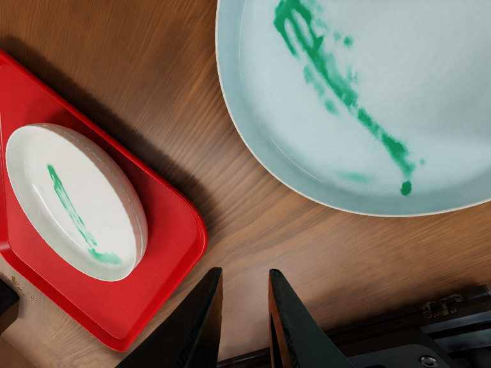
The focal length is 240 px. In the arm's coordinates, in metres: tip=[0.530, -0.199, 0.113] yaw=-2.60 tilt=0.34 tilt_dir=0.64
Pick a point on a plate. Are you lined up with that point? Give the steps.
Plate: at (132, 199)
Spot straight below the gripper: (296, 178)
Offset right in the image: about -0.145 m
Offset up in the image: about -0.034 m
Image right, in the arm's axes = (cos(yaw), sin(yaw)) = (cos(-2.60), sin(-2.60)) = (-0.857, -0.516)
Image up, in the arm's axes = (-sin(yaw), cos(yaw)) = (0.516, -0.857)
Move = offset right * image right + offset up * image up = -0.145 * (-0.857, -0.516) + (-0.034) * (0.516, -0.857) = (0.107, 0.104) m
Goal = tip + move = (0.530, -0.199) + (0.107, 0.104) = (0.637, -0.095) m
Distance to move = sqrt(0.107^2 + 0.104^2) = 0.149 m
Lined up (within 0.02 m)? 0.149 >= 0.02, so no
